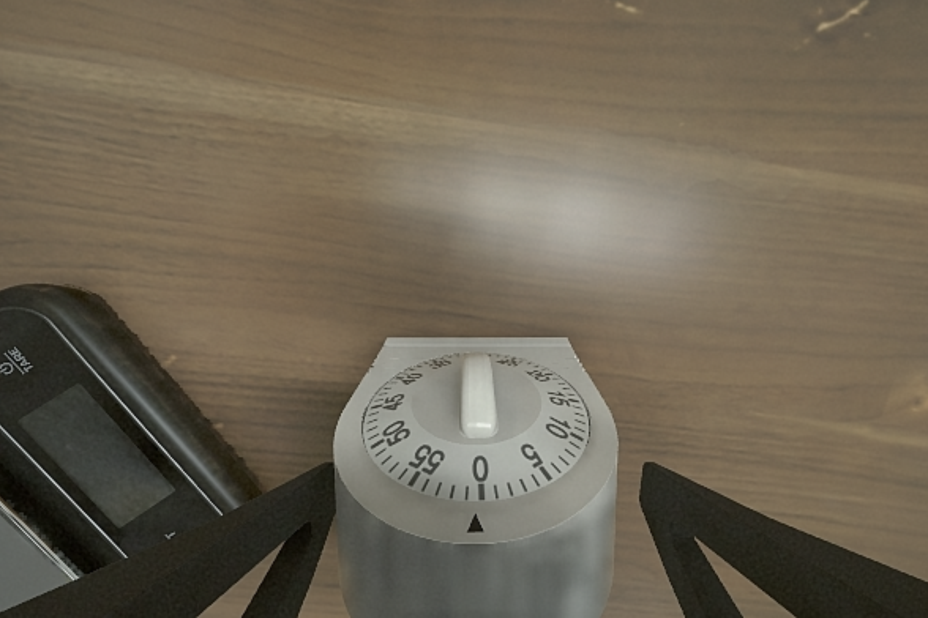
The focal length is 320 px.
How far left/right must the TCP travel to sit in line with pixel <209, 59>? Tell me briefly. -> About 4 inches to the left.
Is pixel <177, 109> left or right of the gripper, and by how much? Tell me briefly. -> Maybe 5 inches to the left.
In gripper coordinates, how is pixel <594, 294> offset from the fingertips? Answer in a sentence. -> The fingertips need to go 2 inches to the right, 2 inches up and 2 inches forward.
Question for the scene: gripper goes 0.9 inches ahead in its facing direction — is pixel <209, 59> still beyond it? Return a boolean. -> true
Tell me the up/down offset of pixel <209, 59> relative to the end effector's line of sight in the wrist image. Answer in a sentence. -> Pixel <209, 59> is 5 inches up.
gripper pushed 4 inches where it points... still short of pixel <177, 109>? Return a boolean. -> false
